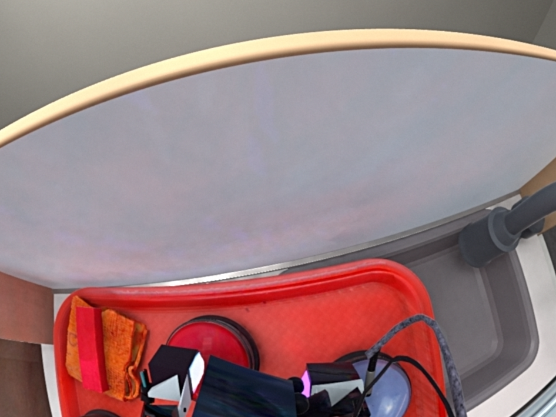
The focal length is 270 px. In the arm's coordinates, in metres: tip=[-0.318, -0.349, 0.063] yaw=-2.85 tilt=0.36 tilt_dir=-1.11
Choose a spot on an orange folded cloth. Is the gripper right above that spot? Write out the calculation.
Orange folded cloth: pixel (126, 331)
Going straight down, the gripper lands at: (262, 355)
Error right in the picture ≈ -0.125 m
Error up in the picture ≈ 0.008 m
Picture right, in the arm's axes = (cos(yaw), sin(yaw)) = (cos(-2.85), sin(-2.85)) = (-0.958, -0.287)
Picture up, in the arm's axes = (-sin(yaw), cos(yaw)) = (0.287, -0.958)
Move = error right × picture right + error up × picture up = -0.125 × (-0.958, -0.287) + 0.008 × (0.287, -0.958) = (0.122, 0.028) m
New position = tip + move = (-0.318, -0.349) + (0.122, 0.028) = (-0.196, -0.321) m
Distance to move = √(0.122² + 0.028²) = 0.125 m
Lined up (within 0.02 m)? 0.125 ≥ 0.02, so no
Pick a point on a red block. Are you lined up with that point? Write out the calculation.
Red block: pixel (94, 364)
Going straight down, the gripper lands at: (262, 355)
Error right in the picture ≈ -0.150 m
Error up in the picture ≈ -0.030 m
Picture right, in the arm's axes = (cos(yaw), sin(yaw)) = (cos(-2.85), sin(-2.85)) = (-0.958, -0.287)
Picture up, in the arm's axes = (-sin(yaw), cos(yaw)) = (0.287, -0.958)
Move = error right × picture right + error up × picture up = -0.150 × (-0.958, -0.287) + (-0.030) × (0.287, -0.958) = (0.135, 0.072) m
New position = tip + move = (-0.318, -0.349) + (0.135, 0.072) = (-0.183, -0.277) m
Distance to move = √(0.135² + 0.072²) = 0.153 m
Lined up (within 0.02 m)? 0.153 ≥ 0.02, so no
